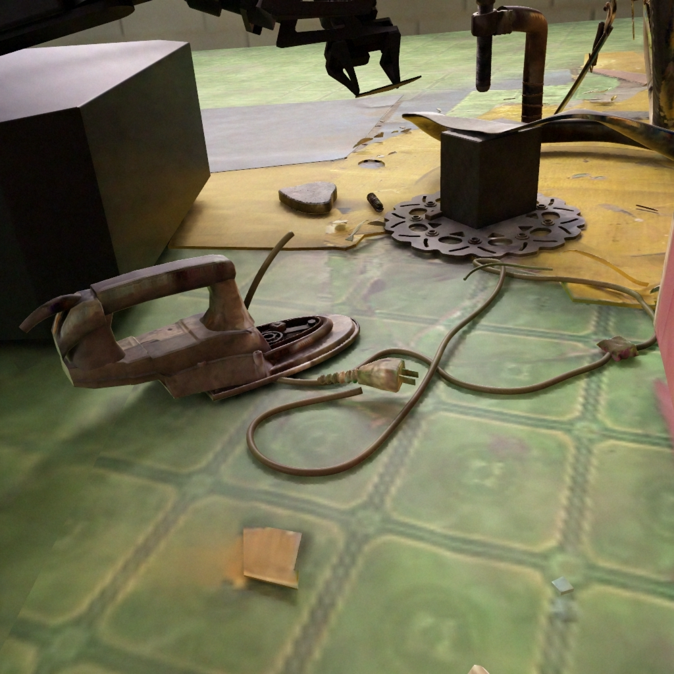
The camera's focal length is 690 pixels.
### Need depth of the small orange scrap at (282, 546) from the camera.
47.8 cm

### Need depth of the surface at (18, 6) from the camera.
56.0 cm

### Need depth of the small grey slab at (322, 195) from the camera.
108.8 cm

### Need depth of the rusty clothes iron at (193, 361) from the camera.
63.1 cm

